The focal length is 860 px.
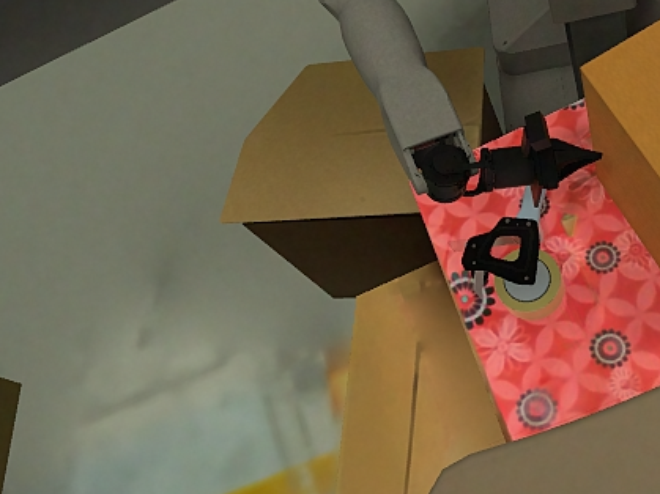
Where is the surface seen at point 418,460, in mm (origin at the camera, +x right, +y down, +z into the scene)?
(174, 416, 1674)

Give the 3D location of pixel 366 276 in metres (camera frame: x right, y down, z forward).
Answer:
(0.094, 0.072, 2.163)

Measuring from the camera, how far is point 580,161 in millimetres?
1176

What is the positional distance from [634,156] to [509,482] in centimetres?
69.0

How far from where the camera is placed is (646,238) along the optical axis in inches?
51.71

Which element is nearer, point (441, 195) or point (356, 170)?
point (441, 195)

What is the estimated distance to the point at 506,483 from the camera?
53.8 cm

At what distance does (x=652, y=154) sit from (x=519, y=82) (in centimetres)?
112.9

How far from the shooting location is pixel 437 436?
1.676m

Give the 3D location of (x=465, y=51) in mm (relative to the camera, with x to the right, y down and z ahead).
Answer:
(285, -411, 1782)

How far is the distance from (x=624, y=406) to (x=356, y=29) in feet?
2.834

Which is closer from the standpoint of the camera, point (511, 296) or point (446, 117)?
point (446, 117)

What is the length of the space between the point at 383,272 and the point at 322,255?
0.578 ft

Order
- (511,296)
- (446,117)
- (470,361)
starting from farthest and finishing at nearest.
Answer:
(470,361), (511,296), (446,117)

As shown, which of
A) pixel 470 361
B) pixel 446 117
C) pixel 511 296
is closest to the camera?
pixel 446 117

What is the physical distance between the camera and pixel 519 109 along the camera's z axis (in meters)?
2.106

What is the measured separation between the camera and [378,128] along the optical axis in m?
1.792

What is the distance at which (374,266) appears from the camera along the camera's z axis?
208.4 cm

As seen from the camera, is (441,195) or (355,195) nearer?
(441,195)

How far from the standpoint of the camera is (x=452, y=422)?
1.674 metres

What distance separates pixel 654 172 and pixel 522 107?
3.579ft

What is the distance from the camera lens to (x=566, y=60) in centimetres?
208.0

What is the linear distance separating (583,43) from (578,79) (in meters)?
0.142
